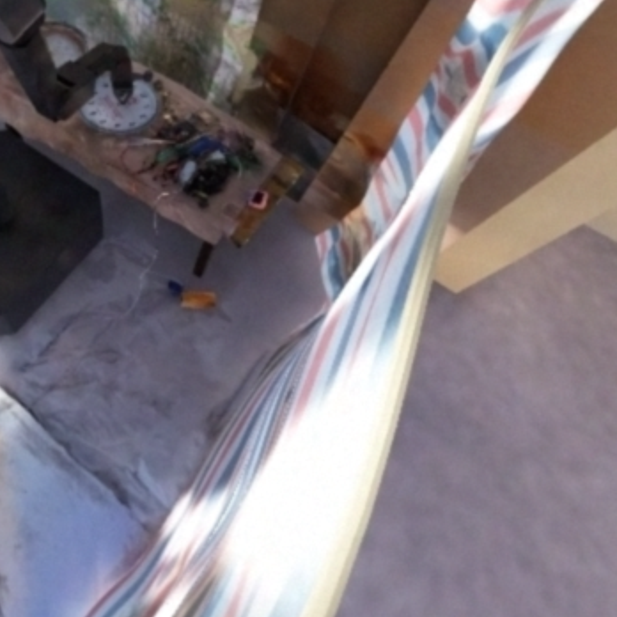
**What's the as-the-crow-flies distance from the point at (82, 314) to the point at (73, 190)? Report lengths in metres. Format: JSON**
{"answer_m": 0.47}

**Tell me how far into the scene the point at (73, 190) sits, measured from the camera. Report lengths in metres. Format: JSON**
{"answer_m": 1.37}

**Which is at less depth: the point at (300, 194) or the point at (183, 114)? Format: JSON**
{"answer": "point at (183, 114)"}

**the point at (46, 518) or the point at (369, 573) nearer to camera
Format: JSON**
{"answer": "point at (46, 518)"}

